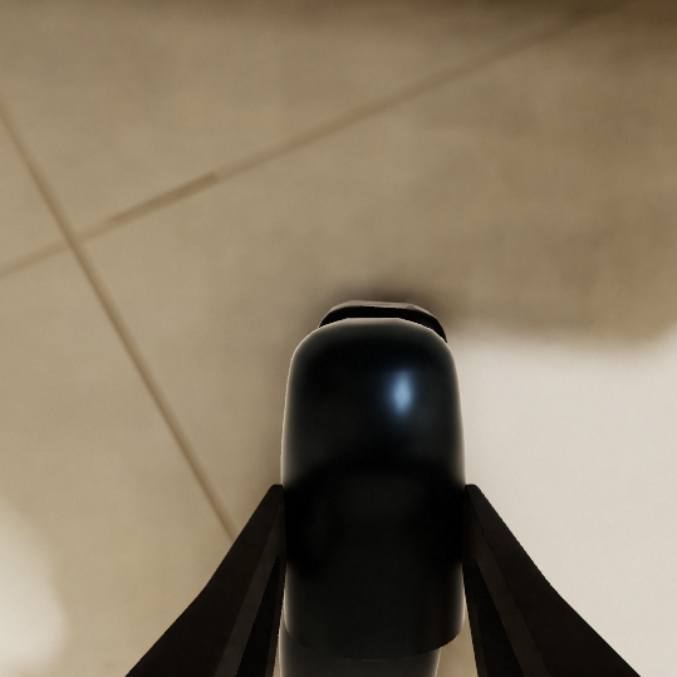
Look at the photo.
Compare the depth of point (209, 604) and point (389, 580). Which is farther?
Point (389, 580)
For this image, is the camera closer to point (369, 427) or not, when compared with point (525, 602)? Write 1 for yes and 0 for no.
0
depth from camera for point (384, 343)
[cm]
9.6cm
